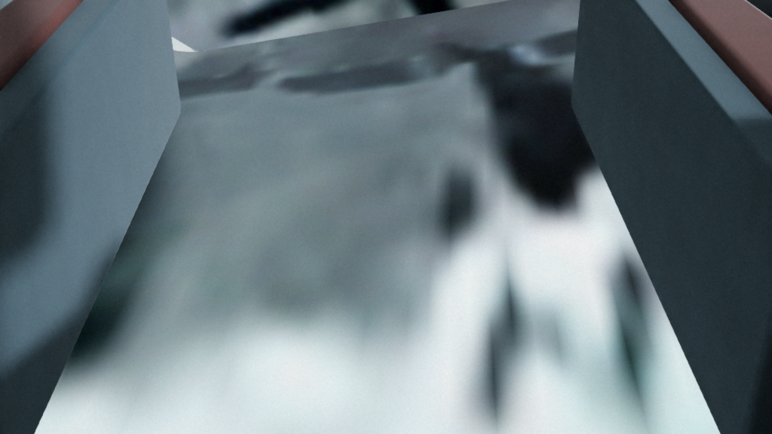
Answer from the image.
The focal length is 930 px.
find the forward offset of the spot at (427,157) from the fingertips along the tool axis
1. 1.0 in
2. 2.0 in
1
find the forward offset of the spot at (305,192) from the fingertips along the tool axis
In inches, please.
0.7 in.
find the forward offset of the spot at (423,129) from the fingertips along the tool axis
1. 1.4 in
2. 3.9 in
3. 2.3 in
1
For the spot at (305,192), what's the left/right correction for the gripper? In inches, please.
Left 0.4 in.
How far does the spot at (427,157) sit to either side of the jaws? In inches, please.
Right 0.3 in.
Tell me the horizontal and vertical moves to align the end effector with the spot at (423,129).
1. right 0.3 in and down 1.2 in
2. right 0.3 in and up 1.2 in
1
